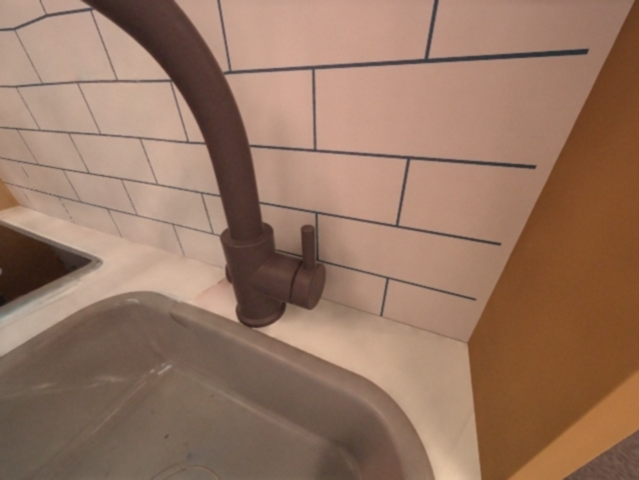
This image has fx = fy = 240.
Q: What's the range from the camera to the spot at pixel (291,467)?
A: 151 millimeters
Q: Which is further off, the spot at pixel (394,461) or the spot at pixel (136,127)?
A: the spot at pixel (136,127)
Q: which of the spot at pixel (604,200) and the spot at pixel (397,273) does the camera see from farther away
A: the spot at pixel (397,273)
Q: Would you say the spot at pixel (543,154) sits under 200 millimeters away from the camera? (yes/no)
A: yes
